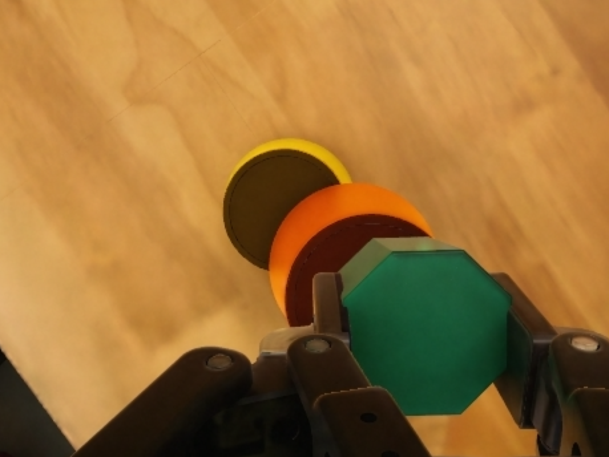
Of the spot at [319, 255] and the spot at [455, 197], the camera is farther from the spot at [455, 197].
The camera sees the yellow cup at [263, 186] at a depth of 0.30 metres.
The estimated distance from the spot at [160, 397] to the yellow cup at [263, 186] is 0.20 metres.
The depth offset of the spot at [354, 59] relative to the spot at [295, 383] is 0.26 metres.
Along the camera's viewing axis, the spot at [236, 191] is 0.30 metres out.
In camera coordinates, the spot at [160, 397] has a depth of 0.10 metres.
